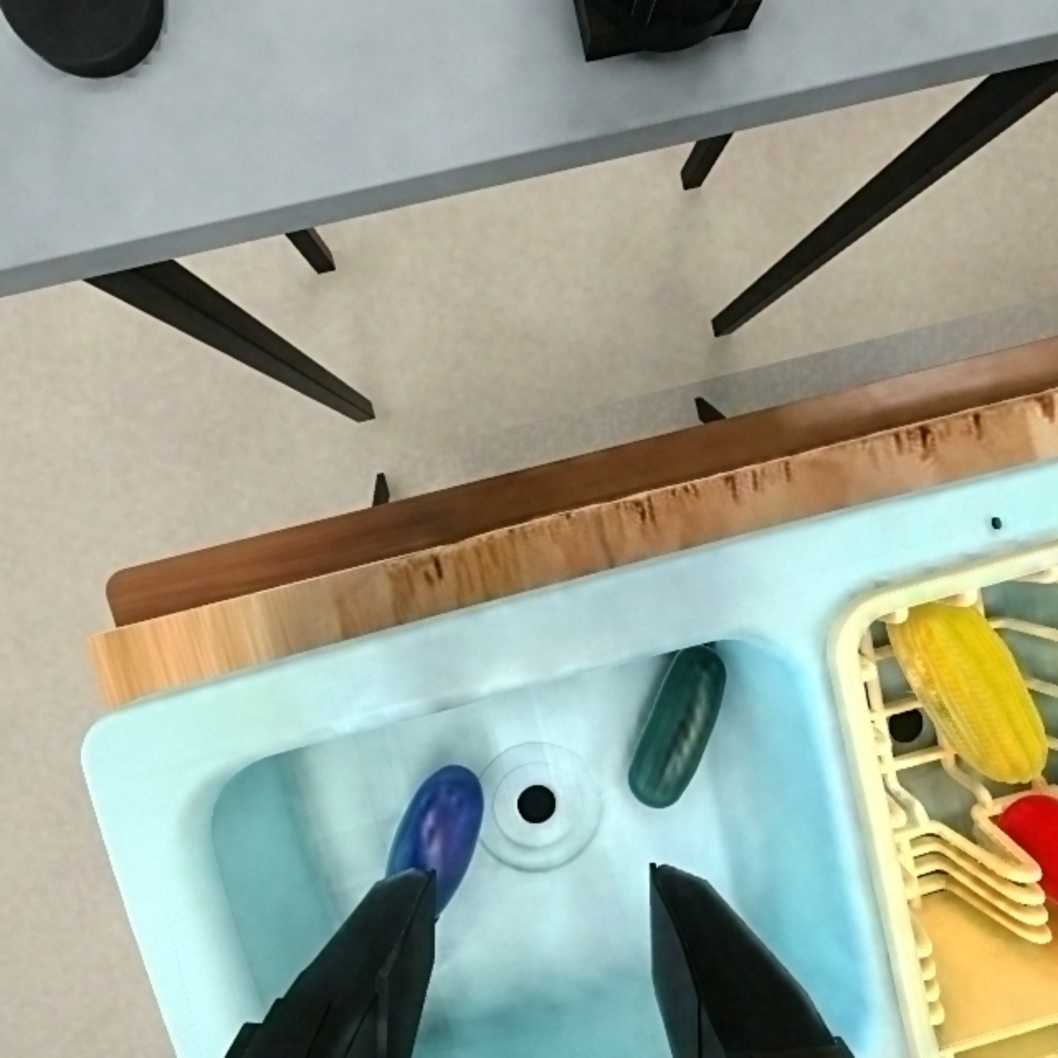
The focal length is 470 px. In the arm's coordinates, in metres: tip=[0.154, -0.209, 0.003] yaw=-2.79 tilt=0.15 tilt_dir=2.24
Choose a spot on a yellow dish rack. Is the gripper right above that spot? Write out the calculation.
Yellow dish rack: pixel (962, 997)
Going straight down, the gripper lands at: (525, 725)
Offset right in the picture: about 0.157 m
Offset up in the picture: about -0.080 m
Picture right, in the arm's axes = (cos(yaw), sin(yaw)) = (cos(-2.79), sin(-2.79)) = (-0.939, -0.344)
Picture up, in the arm's axes = (-sin(yaw), cos(yaw)) = (0.344, -0.939)
Move = offset right * picture right + offset up * picture up = 0.157 * (-0.939, -0.344) + (-0.080) * (0.344, -0.939) = (-0.175, 0.021) m
Goal = tip + move = (0.154, -0.209) + (-0.175, 0.021) = (-0.021, -0.188) m
Distance to move = sqrt((-0.175)^2 + 0.021^2) = 0.176 m
Lined up (within 0.02 m)? 0.176 >= 0.02, so no
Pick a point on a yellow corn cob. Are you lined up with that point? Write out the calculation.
Yellow corn cob: pixel (979, 665)
Going straight down, the gripper lands at: (525, 725)
Offset right in the picture: about 0.166 m
Offset up in the picture: about 0.039 m
Picture right, in the arm's axes = (cos(yaw), sin(yaw)) = (cos(-2.79), sin(-2.79)) = (-0.939, -0.344)
Picture up, in the arm's axes = (-sin(yaw), cos(yaw)) = (0.344, -0.939)
Move = offset right * picture right + offset up * picture up = 0.166 * (-0.939, -0.344) + 0.039 * (0.344, -0.939) = (-0.142, -0.094) m
Goal = tip + move = (0.154, -0.209) + (-0.142, -0.094) = (0.012, -0.303) m
Distance to move = sqrt((-0.142)^2 + (-0.094)^2) = 0.170 m
Lined up (within 0.02 m)? 0.170 >= 0.02, so no
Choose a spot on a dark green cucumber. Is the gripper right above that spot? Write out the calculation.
Dark green cucumber: pixel (685, 721)
Going straight down, the gripper lands at: (525, 725)
Offset right in the picture: about 0.062 m
Offset up in the picture: about 0.012 m
Picture right, in the arm's axes = (cos(yaw), sin(yaw)) = (cos(-2.79), sin(-2.79)) = (-0.939, -0.344)
Picture up, in the arm's axes = (-sin(yaw), cos(yaw)) = (0.344, -0.939)
Move = offset right * picture right + offset up * picture up = 0.062 * (-0.939, -0.344) + 0.012 * (0.344, -0.939) = (-0.054, -0.033) m
Goal = tip + move = (0.154, -0.209) + (-0.054, -0.033) = (0.100, -0.242) m
Distance to move = sqrt((-0.054)^2 + (-0.033)^2) = 0.063 m
Lined up (within 0.02 m)? 0.063 >= 0.02, so no
